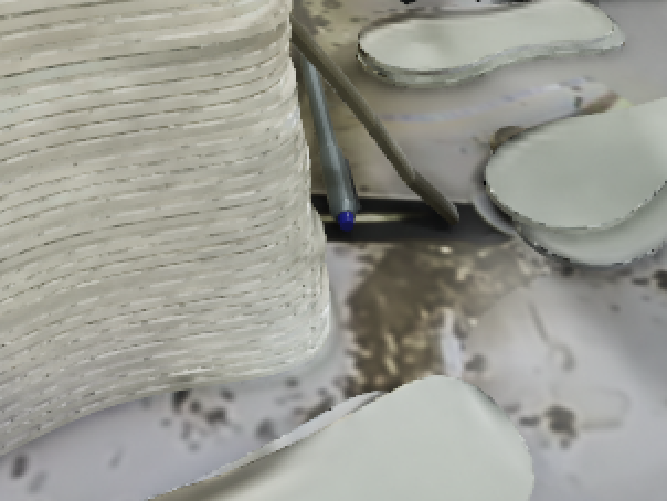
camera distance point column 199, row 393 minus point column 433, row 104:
-0.119 m
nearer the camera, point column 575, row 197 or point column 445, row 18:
Point column 575, row 197
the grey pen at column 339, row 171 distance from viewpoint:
0.328 m
